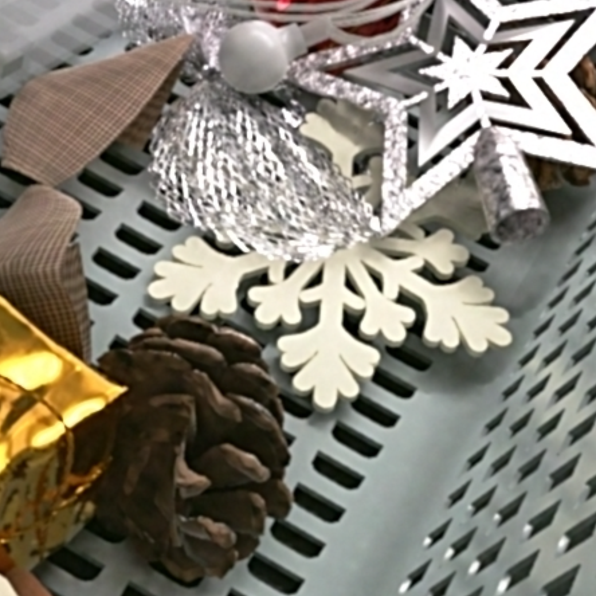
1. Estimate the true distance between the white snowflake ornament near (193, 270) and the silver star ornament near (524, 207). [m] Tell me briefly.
0.071m or so.
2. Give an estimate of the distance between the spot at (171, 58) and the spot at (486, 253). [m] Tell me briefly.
Roughly 0.088m in a straight line.
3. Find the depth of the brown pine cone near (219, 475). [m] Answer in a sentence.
The depth is 0.227m.
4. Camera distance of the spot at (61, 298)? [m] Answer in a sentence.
The depth is 0.238m.
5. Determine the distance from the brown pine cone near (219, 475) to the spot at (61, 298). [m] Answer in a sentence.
My estimate is 0.042m.
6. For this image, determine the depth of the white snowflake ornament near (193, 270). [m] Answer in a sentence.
I'd estimate 0.294m.
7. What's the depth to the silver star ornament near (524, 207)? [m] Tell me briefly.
Around 0.290m.
